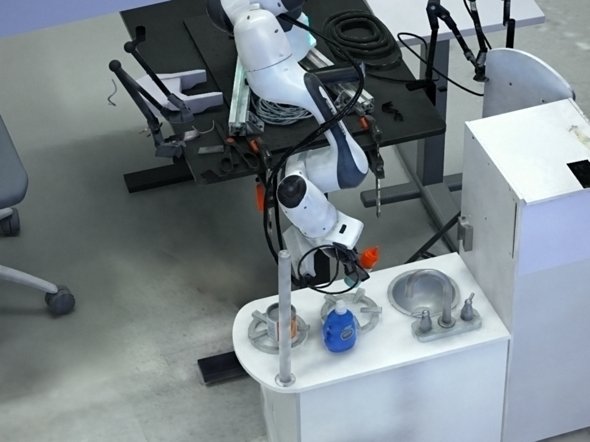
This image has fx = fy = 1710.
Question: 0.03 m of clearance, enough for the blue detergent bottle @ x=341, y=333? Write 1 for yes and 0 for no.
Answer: 0

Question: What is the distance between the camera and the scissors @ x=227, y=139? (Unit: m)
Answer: 3.91

